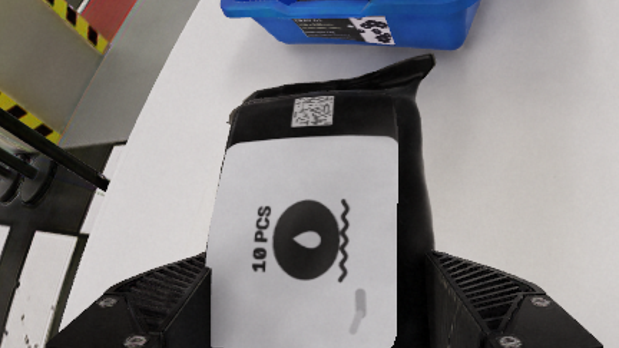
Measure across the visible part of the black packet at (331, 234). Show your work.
Physical size ≈ 7.1 cm
Endpoints: (209, 227), (435, 240)
Size in the image = sqrt((435 - 209)^2 + (240 - 227)^2) = 226 px
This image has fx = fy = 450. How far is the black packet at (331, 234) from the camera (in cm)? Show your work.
Depth = focal length * physical size / size in the image = 450 * 7.1 / 226 = 14.1 cm
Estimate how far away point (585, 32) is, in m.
0.302
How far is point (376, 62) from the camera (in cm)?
36.9
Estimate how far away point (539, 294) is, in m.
0.104
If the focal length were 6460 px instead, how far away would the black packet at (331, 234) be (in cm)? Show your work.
Depth = focal length * physical size / size in the image = 6460 * 7.1 / 226 = 202.9 cm
